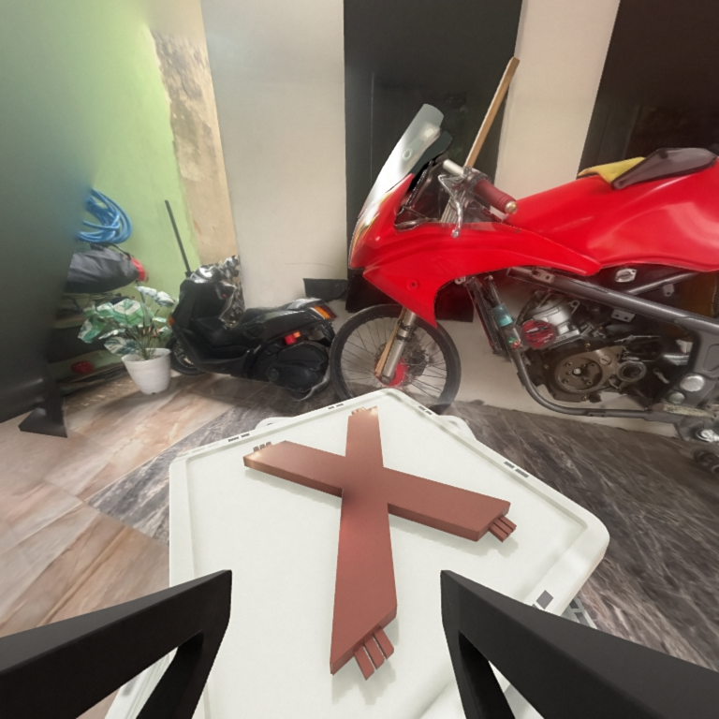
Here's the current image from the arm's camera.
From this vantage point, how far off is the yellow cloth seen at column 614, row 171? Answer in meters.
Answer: 0.665 meters
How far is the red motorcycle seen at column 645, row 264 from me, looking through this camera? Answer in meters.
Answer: 0.739 meters
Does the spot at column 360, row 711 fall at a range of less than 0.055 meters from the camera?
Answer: no
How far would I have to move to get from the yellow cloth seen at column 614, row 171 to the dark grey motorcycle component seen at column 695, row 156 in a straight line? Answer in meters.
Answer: 0.137 meters
